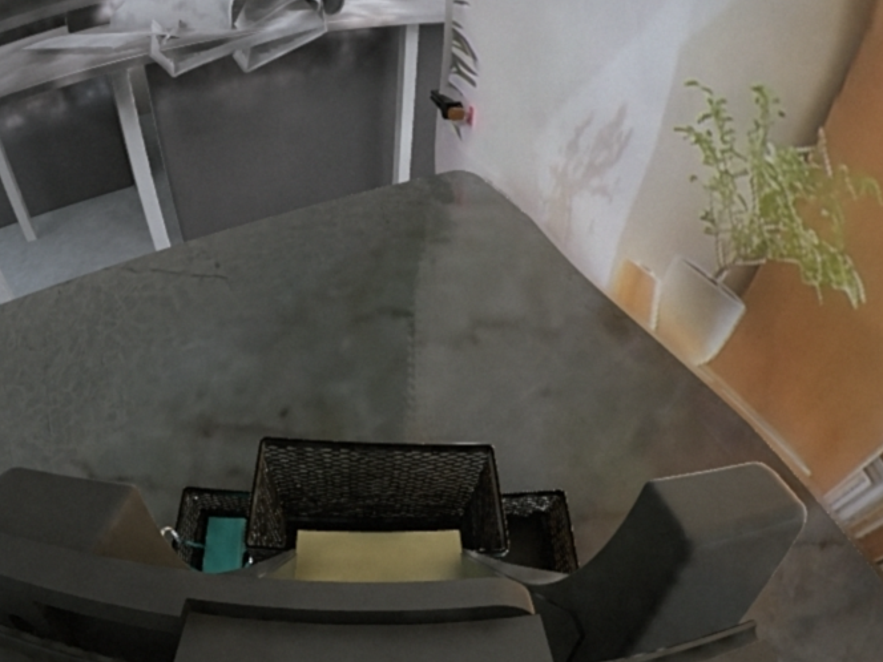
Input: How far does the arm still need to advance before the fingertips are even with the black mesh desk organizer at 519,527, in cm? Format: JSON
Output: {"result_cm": 9.9}
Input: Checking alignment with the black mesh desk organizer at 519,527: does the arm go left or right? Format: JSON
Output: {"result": "right"}
